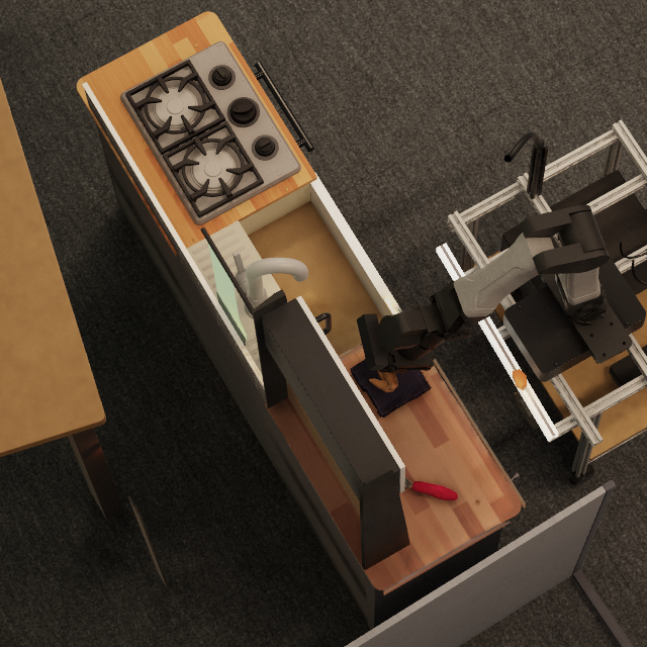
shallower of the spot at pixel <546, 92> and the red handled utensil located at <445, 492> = red handled utensil located at <445, 492>
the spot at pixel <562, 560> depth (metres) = 4.64
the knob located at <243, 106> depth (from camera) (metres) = 4.60
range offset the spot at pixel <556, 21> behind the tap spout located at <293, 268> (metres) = 0.94
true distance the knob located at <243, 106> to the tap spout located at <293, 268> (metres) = 0.42
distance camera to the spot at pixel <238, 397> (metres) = 4.93
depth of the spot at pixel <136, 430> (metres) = 5.00
